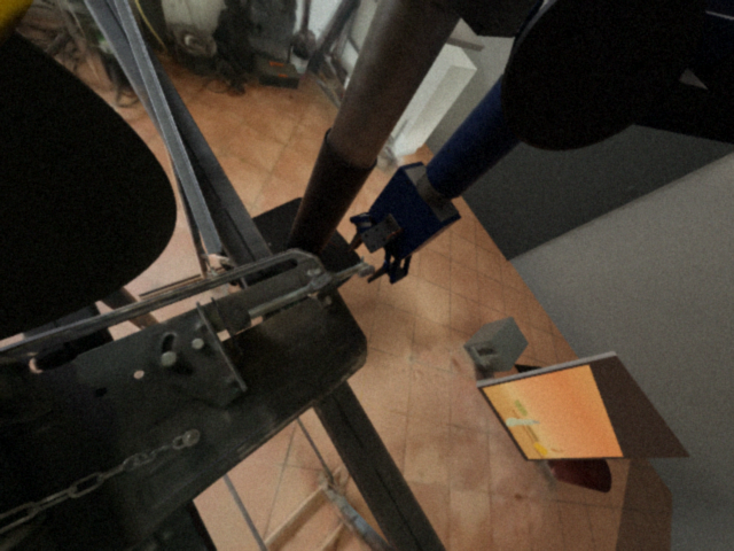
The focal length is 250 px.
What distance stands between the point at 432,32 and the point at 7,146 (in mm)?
542

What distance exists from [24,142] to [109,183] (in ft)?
0.11

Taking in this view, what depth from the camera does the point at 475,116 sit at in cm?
19.8

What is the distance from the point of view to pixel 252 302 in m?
0.38

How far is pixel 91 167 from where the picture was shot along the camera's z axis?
0.408ft

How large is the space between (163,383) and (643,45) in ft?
1.49

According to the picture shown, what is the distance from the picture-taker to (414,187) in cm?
26.8

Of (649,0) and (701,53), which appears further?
(701,53)

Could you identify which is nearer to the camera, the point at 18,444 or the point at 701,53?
the point at 701,53

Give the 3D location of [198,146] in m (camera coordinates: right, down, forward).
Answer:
(-0.335, -0.257, 0.499)

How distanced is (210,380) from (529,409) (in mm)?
1932

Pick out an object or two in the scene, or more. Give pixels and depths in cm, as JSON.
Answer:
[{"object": "grey steel bar", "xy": [215, 242], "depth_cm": 44.0}, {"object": "grey steel rail", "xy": [369, 459], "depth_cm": 41.7}, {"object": "rectangular panel", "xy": [561, 395], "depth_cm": 148.2}]

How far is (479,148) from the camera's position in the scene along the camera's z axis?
204 millimetres

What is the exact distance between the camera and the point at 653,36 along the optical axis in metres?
0.09

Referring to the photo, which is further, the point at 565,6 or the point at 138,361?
the point at 138,361

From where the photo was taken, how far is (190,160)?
482mm

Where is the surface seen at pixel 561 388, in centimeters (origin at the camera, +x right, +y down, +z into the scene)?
(114.3, 66.4, 147.2)

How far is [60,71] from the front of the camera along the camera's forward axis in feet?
0.30
